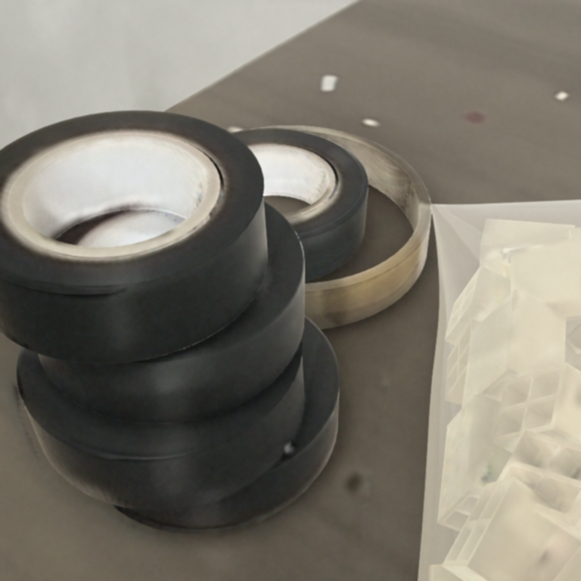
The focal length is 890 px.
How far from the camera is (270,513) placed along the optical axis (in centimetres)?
20.5

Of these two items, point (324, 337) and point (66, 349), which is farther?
point (324, 337)

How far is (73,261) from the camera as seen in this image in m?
0.159

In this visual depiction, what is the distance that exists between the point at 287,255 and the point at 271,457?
0.044 meters

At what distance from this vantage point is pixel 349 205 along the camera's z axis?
264mm

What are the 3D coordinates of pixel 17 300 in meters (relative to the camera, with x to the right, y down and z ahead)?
(-0.049, 0.002, 0.159)

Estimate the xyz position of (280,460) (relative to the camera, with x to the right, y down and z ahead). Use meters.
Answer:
(-0.002, 0.037, 0.195)

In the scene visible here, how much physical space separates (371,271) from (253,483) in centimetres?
7.7

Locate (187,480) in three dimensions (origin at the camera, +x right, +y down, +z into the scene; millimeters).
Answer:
(-21, 38, 179)

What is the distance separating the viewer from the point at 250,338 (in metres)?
0.172

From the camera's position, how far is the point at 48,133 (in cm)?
19.1

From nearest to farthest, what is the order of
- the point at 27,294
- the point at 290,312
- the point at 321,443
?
the point at 27,294
the point at 290,312
the point at 321,443

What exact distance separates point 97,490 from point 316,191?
13.8 centimetres

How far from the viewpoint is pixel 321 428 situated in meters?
0.202

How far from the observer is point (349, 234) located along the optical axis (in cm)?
26.6

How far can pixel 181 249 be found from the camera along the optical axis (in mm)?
161

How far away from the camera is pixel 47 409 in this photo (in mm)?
183

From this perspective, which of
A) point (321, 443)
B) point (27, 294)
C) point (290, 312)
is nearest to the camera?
point (27, 294)

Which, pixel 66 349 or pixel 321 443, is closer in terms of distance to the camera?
pixel 66 349

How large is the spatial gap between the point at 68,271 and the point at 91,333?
0.012 m

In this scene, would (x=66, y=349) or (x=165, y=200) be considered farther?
(x=165, y=200)

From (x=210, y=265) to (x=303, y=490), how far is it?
0.074 m

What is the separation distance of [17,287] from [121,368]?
0.025 metres
